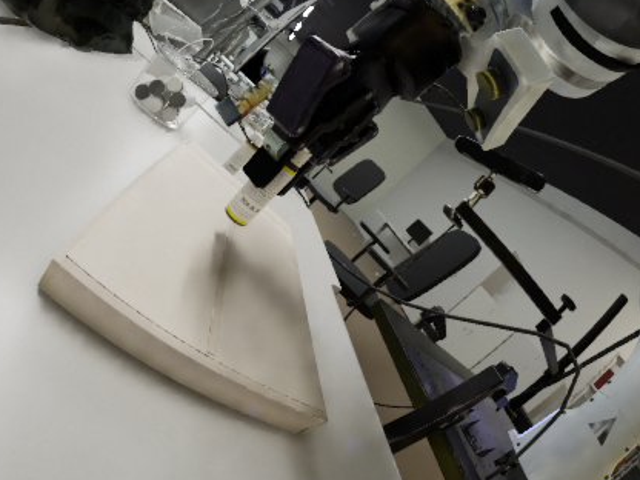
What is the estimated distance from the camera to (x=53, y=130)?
179 mm

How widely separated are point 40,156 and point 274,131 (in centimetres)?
17.0

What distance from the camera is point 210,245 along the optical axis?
223 millimetres

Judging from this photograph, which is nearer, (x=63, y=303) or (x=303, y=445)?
(x=63, y=303)

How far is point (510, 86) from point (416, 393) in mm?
352

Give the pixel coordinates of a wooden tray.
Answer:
[199,303]

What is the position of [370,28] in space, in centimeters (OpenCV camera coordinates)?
(3.3, -14.0, 17.6)

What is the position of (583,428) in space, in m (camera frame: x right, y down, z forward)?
(0.325, 0.240, 0.249)

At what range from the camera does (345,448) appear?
0.680ft

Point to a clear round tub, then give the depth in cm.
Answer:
[165,82], 34.2 cm

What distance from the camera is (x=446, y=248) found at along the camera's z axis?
1686mm

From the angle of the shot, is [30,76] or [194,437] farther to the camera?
[30,76]

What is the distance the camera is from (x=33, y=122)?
0.527ft

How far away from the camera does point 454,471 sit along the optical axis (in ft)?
0.847

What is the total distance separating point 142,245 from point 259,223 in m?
0.182

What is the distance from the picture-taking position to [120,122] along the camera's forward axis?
0.285 m

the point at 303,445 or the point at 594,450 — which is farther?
the point at 594,450

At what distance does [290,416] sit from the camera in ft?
0.558

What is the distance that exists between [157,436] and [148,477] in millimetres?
22
